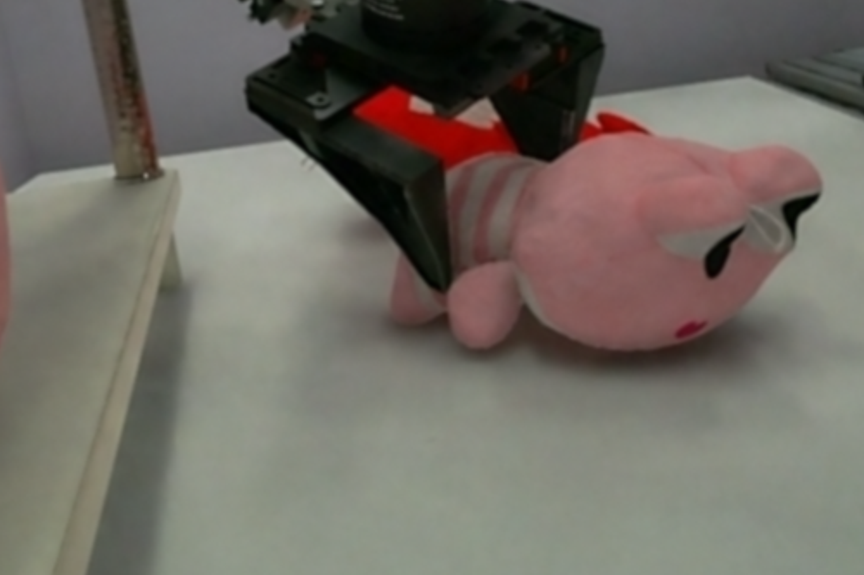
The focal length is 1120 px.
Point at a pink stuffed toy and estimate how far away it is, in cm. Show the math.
Pixel: (622, 202)
Opposite edges: (605, 346), (607, 134)
Apparent span = √((607 − 605)² + (346 − 134)²) = 212 px
Actual span ≈ 8.5 cm
Distance = focal length × actual span ÷ apparent span = 1120 × 8.5 ÷ 212 = 44.9 cm
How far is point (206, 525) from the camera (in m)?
0.37
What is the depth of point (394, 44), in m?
0.47
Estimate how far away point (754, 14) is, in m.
1.16
